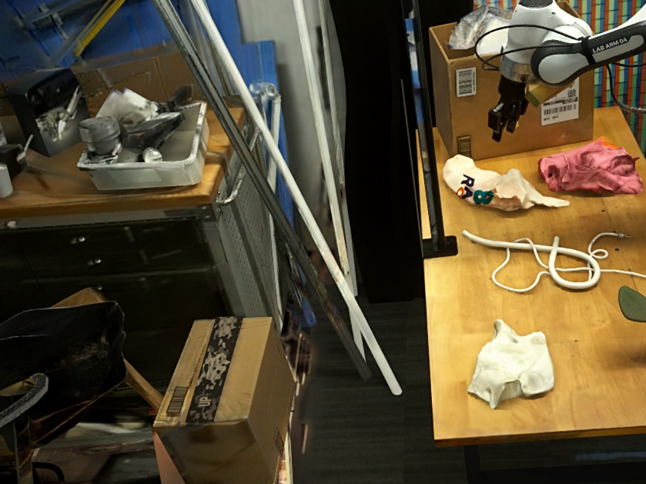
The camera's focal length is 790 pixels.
What's the z-distance of the cardboard box at (217, 404) from the camera?
Answer:
171 centimeters
Along the viewing direction, how far away is the crumpled pink cloth at (597, 168)?
Answer:
194 centimeters
camera to the spot at (499, 75) distance pls
Answer:
207 centimeters
